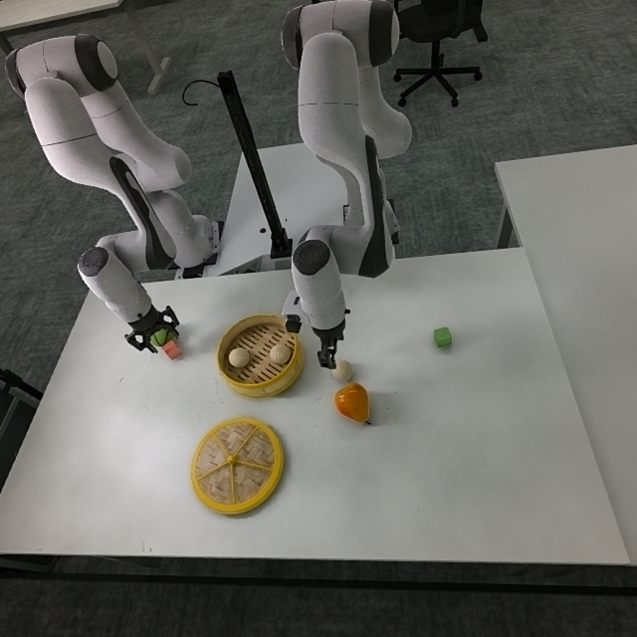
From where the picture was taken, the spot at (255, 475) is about 95.6 cm away.
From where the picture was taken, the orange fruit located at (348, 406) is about 96.9 cm away.
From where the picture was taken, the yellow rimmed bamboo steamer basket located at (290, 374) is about 107.8 cm away.
